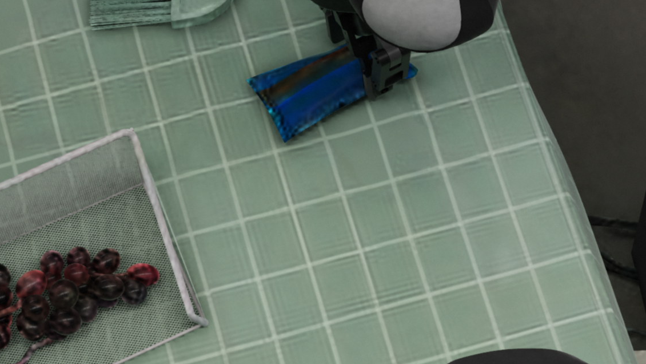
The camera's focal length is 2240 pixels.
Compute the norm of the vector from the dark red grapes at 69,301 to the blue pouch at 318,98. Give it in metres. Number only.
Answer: 0.25
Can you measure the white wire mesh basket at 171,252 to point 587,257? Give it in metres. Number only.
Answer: 0.31
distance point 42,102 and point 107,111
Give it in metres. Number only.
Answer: 0.05
